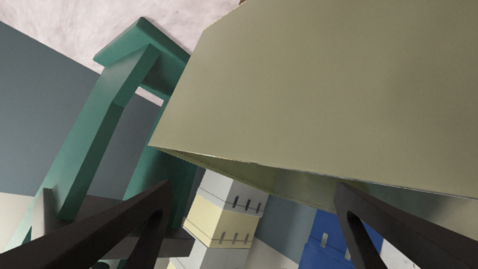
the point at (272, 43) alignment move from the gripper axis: right: 1.1 in / up: 2.6 in
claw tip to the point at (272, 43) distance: 9.1 in
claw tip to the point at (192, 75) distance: 14.5 in
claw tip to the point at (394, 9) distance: 7.8 in
